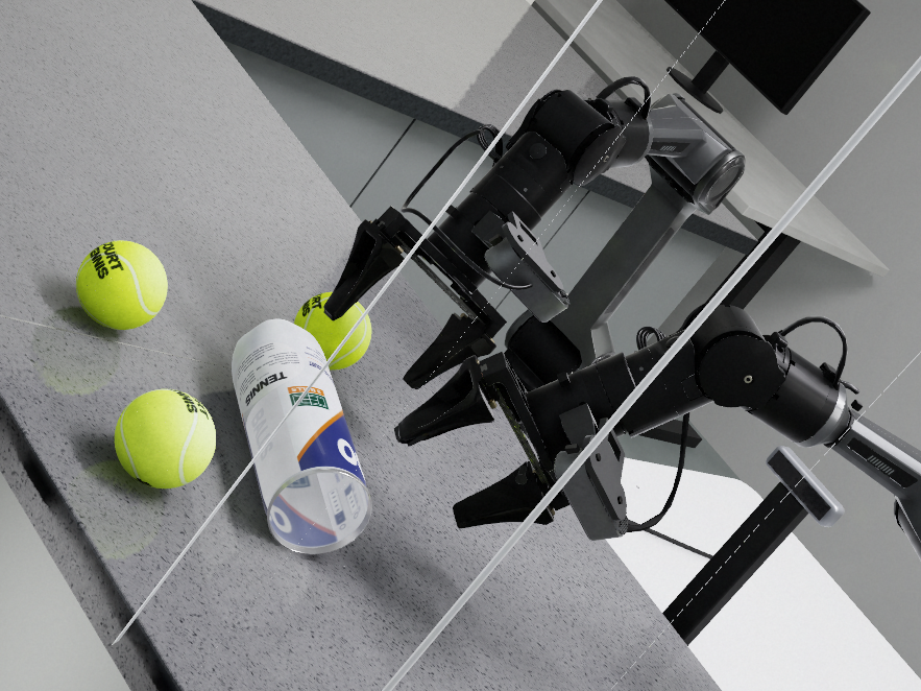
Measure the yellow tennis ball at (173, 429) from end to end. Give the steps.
Real span ≈ 6.7 cm
Endpoints: (129, 474), (200, 402)
Apparent span = √((200 - 129)² + (474 - 402)²) = 101 px
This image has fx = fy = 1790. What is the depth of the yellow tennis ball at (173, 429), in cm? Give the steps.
Depth = focal length × real span / apparent span = 1790 × 6.7 / 101 = 118.7 cm
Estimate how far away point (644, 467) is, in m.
2.20
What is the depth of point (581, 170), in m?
1.43
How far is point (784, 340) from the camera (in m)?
1.31
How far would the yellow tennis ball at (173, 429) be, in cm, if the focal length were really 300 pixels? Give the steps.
Depth = focal length × real span / apparent span = 300 × 6.7 / 101 = 19.9 cm
